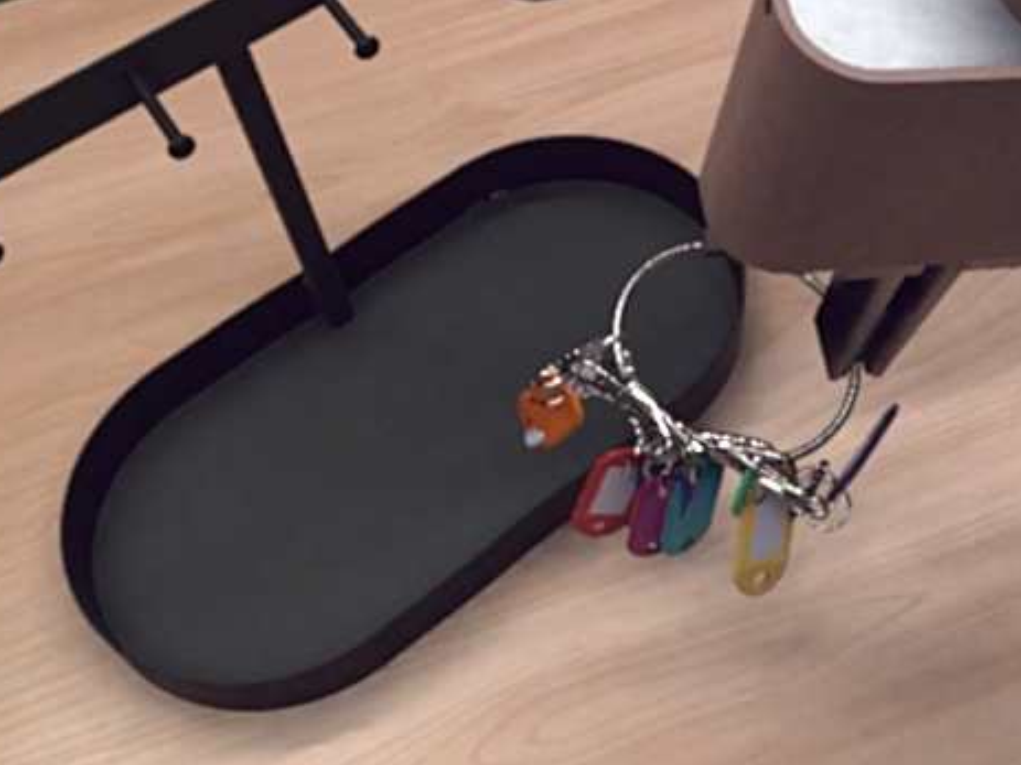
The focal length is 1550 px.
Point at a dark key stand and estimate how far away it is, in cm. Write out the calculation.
Position in the image: (265, 523)
Opposite edges: (188, 11), (495, 579)
Size in pixels = sqrt((495 - 188)**2 + (579 - 11)**2) = 646 px
Actual size ~ 23.1 cm
Depth = focal length * actual size / size in pixels = 1550 * 23.1 / 646 = 55.4 cm
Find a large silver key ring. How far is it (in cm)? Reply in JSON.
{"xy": [768, 516], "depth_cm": 51.8}
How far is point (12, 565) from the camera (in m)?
0.604
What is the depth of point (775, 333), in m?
0.654
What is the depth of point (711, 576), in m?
0.590
